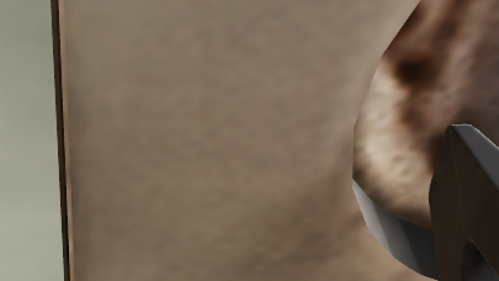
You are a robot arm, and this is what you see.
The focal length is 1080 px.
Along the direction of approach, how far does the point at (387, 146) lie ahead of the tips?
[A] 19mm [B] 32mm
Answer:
[A] 19mm
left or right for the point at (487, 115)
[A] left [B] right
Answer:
[B] right
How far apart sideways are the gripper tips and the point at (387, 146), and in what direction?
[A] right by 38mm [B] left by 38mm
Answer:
[A] right by 38mm
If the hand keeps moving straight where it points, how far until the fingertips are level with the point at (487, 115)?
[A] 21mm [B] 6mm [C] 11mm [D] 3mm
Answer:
[A] 21mm
